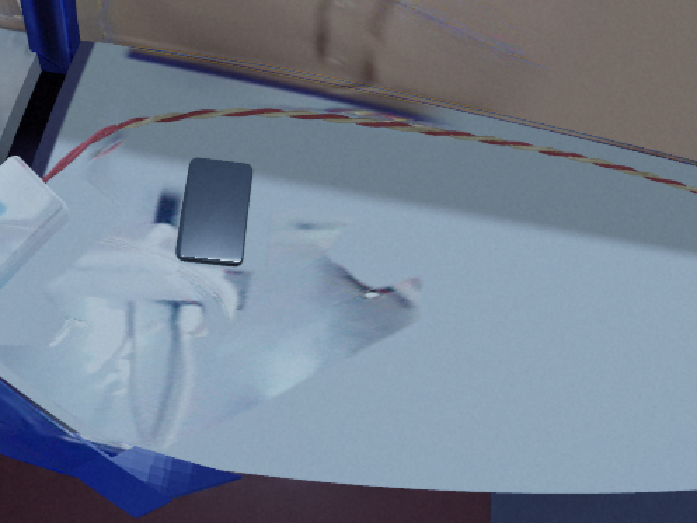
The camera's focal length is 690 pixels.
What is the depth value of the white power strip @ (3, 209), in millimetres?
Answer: roughly 545 millimetres
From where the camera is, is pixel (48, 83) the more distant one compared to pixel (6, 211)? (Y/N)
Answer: Y
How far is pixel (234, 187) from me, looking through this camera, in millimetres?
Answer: roughly 614 millimetres
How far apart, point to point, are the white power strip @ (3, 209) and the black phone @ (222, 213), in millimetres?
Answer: roughly 197 millimetres
